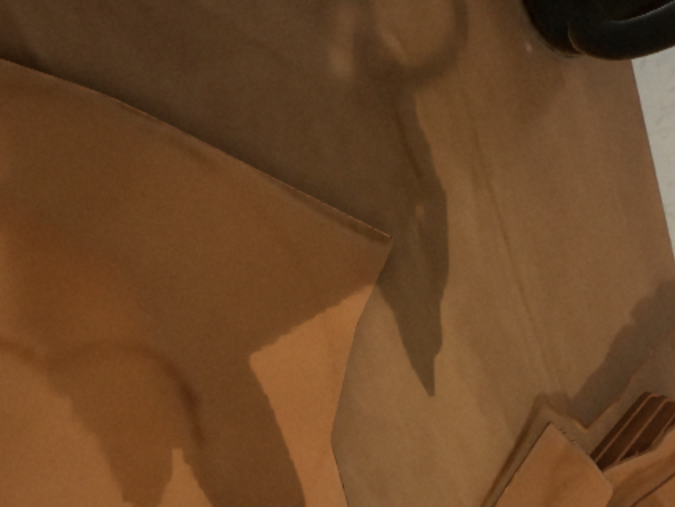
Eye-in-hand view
Pixel (53, 392) sits 9.2 cm from the camera.
The estimated depth of pixel (157, 243) from the camera is 10.0 cm.
Pixel (50, 419) sits 9.2 cm from the camera.
Looking through the camera, pixel (93, 453) is about 9.5 cm away.
Measured from the camera, pixel (232, 229) is 10.6 cm away.
